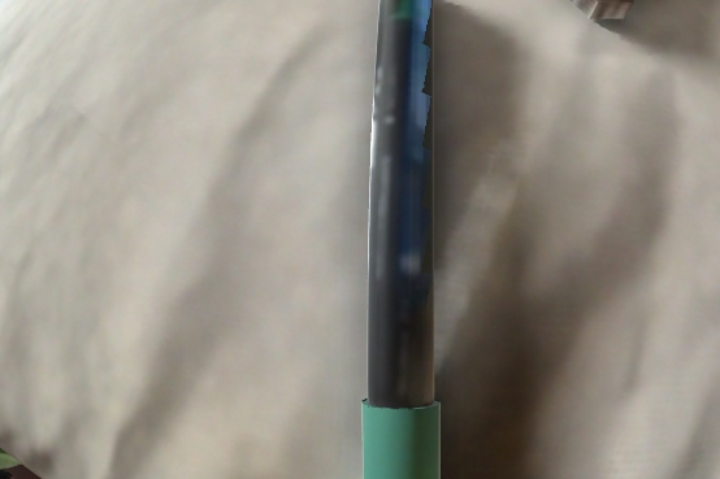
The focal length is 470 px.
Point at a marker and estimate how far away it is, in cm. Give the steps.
Position in the image: (410, 1)
Edges: (369, 184), (433, 184)
Span in the image = 433 - 369 = 64 px
Real span: about 1.3 cm
Depth = focal length * real span / span in the image = 470 * 1.3 / 64 = 9.5 cm
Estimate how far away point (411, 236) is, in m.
0.09
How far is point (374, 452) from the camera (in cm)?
8.1
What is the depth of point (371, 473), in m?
0.08
